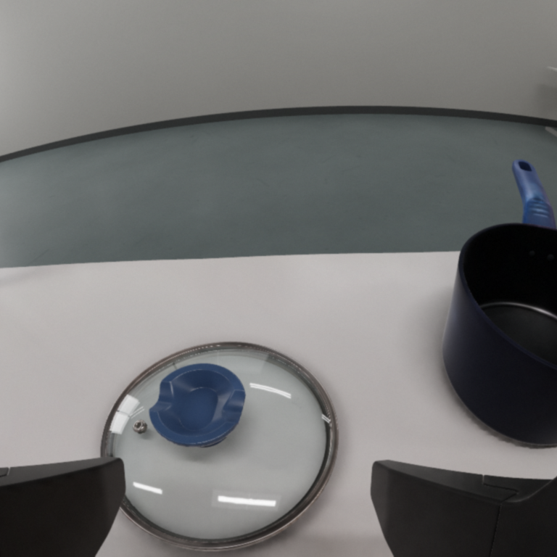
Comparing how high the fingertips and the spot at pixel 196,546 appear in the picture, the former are higher.
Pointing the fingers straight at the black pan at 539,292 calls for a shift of 27.0 cm right and 6.6 cm up.
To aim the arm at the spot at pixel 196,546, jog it 3.4 cm left and 9.1 cm down.
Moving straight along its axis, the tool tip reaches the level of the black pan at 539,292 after 20.6 cm.
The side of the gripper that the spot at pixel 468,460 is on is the right.
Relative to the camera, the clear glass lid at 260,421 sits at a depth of 23.9 cm.
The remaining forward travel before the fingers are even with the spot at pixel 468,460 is 13.4 cm.
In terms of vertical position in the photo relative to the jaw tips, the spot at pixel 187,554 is further down.
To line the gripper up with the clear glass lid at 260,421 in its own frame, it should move 0.3 cm right and 2.1 cm down.
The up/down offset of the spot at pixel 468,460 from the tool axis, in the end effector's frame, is 5.4 cm down.
